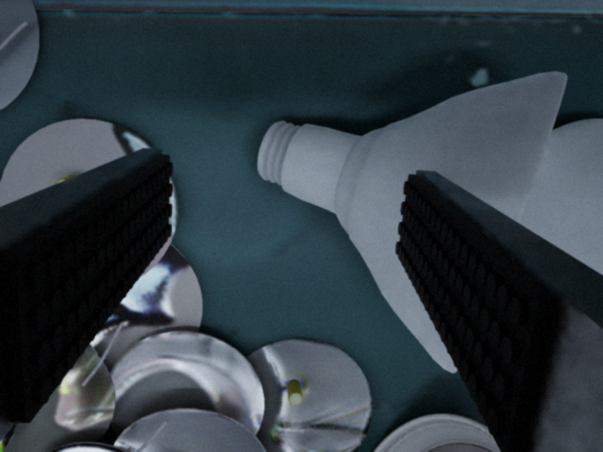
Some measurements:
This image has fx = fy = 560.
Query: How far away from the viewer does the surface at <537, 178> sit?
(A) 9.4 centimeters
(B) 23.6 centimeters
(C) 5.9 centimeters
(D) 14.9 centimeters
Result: (B)
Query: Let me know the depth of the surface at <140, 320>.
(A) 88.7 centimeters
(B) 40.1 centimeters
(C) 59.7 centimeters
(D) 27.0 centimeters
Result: (D)
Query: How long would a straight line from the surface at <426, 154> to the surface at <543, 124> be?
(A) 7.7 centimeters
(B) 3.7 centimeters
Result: (B)
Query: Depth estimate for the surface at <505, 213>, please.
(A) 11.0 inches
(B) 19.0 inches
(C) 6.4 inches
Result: (C)
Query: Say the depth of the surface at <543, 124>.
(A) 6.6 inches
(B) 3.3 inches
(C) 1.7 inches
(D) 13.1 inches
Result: (A)
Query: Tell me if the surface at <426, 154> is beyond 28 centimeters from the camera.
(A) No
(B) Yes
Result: (A)
